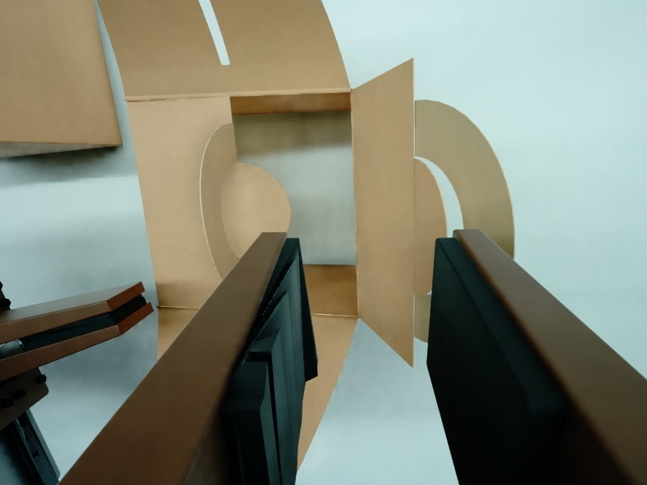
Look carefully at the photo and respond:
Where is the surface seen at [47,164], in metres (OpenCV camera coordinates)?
(-0.187, -0.053, 0.277)

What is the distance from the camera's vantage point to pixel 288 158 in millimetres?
242

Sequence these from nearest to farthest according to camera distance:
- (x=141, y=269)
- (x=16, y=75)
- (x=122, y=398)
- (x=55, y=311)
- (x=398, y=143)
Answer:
(x=398, y=143)
(x=55, y=311)
(x=16, y=75)
(x=141, y=269)
(x=122, y=398)

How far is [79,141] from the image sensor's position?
0.745 ft

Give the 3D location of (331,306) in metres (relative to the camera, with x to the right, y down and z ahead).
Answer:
(0.004, 0.030, 0.182)

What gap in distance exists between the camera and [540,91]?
20.5 cm

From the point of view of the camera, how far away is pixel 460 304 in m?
0.048

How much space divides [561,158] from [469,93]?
0.062m

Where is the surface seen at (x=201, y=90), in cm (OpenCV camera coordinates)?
(-4.8, -6.0, 15.9)

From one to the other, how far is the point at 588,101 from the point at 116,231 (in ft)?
0.979

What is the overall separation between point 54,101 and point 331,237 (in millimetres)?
165

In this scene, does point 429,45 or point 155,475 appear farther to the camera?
point 429,45

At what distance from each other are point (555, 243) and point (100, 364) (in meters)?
0.328

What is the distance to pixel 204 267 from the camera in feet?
0.584

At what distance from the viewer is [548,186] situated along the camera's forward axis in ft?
0.704

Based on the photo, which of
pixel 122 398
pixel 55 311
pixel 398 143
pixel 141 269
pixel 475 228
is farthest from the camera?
pixel 122 398

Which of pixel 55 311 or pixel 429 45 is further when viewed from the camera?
pixel 429 45

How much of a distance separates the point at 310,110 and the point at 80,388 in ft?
0.914

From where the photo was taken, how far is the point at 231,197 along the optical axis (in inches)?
6.57

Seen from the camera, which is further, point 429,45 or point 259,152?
point 259,152

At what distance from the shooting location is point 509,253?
83 millimetres

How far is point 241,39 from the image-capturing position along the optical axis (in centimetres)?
14.2

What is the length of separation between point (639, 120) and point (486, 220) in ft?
0.585
